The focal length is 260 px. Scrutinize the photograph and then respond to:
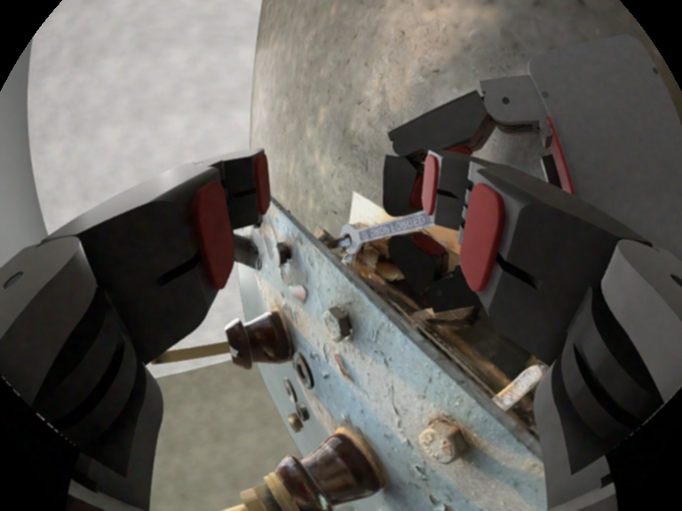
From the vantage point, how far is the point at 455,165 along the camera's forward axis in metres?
0.117

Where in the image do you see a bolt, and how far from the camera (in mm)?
(433, 437), 71 mm

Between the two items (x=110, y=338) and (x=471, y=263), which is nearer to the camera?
(x=110, y=338)

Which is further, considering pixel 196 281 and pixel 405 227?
pixel 405 227

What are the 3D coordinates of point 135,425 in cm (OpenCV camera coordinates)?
(-4.1, 3.4, 3.2)

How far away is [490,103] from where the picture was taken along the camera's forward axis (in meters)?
0.147

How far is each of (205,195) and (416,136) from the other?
18.2 centimetres

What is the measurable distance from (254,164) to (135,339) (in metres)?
0.103

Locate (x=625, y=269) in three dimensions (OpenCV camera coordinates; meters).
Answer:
(0.047, 0.002, 0.024)

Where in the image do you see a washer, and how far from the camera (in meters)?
(305, 365), 0.182 meters

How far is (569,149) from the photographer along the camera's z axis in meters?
0.116

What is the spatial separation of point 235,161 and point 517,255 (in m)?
0.125

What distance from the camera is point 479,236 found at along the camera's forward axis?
0.249 feet

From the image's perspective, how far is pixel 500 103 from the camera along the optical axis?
142 millimetres

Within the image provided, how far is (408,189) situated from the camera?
21.1 centimetres

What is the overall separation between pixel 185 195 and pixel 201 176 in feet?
0.054

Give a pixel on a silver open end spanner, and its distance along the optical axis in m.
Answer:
(400, 224), 0.223 m

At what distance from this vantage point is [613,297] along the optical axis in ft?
0.088

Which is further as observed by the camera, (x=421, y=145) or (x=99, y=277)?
(x=421, y=145)

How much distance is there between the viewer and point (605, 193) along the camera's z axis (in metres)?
0.104
